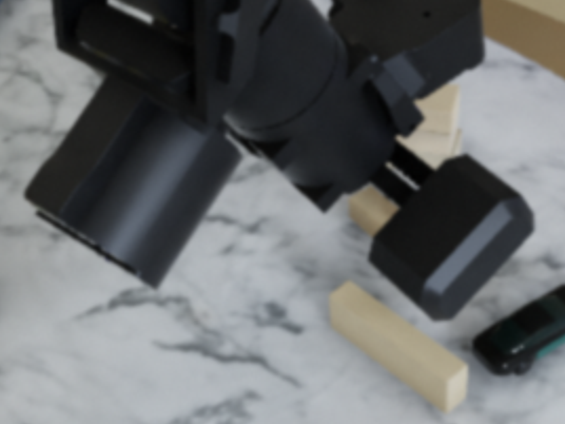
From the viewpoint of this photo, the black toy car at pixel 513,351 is 21 inches away.
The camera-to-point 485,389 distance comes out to 21 inches.
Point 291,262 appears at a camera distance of 23 inches.
